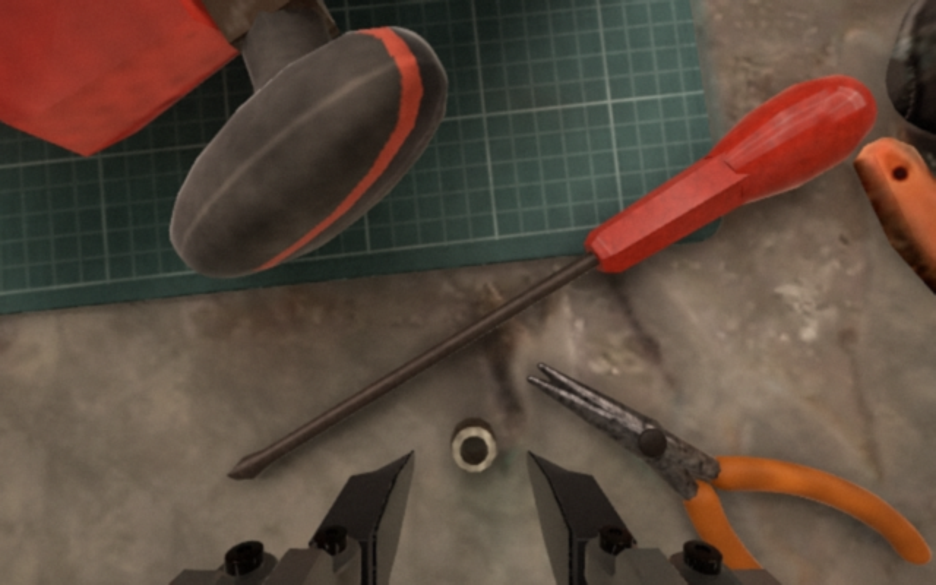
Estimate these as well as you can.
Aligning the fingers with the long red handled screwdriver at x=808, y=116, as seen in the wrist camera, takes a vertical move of 116 millimeters up.
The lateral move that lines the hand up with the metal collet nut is 7 millimeters right.
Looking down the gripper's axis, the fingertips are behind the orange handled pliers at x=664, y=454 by 17 millimeters.
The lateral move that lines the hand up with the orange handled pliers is 73 millimeters right.
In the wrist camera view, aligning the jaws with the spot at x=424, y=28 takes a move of 19 millimeters left and 168 millimeters up.
